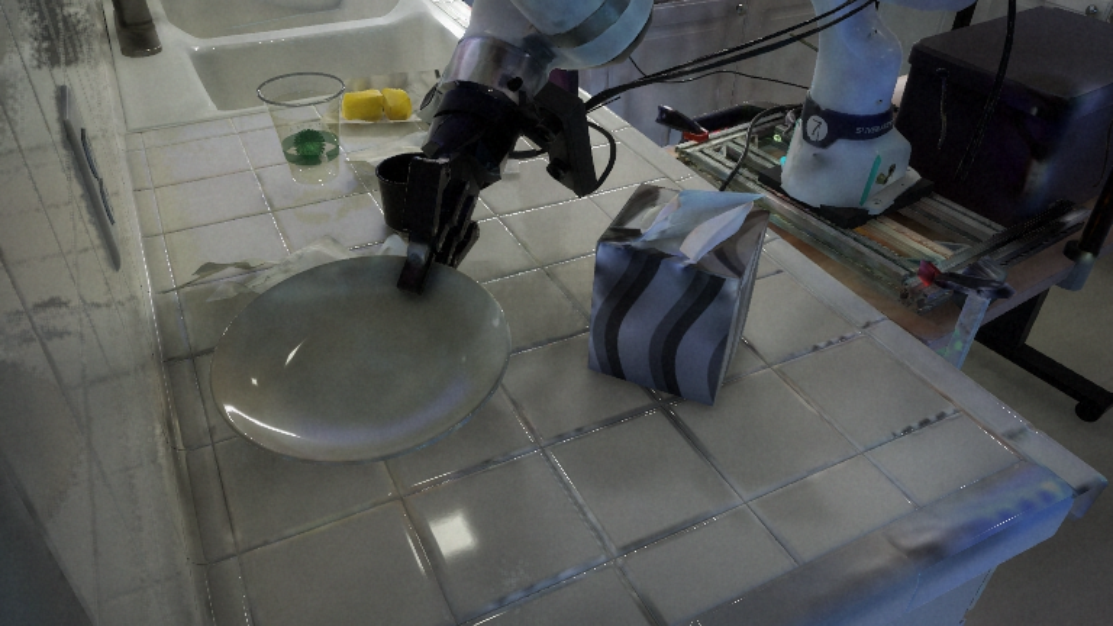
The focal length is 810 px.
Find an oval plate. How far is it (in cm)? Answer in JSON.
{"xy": [332, 400], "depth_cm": 58.7}
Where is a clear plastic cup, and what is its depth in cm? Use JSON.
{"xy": [305, 144], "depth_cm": 89.9}
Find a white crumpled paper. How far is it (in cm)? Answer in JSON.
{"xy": [306, 258], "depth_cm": 78.5}
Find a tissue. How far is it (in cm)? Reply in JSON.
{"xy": [719, 220], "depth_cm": 57.7}
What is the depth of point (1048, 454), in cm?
62.8
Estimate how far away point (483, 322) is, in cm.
63.5
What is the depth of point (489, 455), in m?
0.61
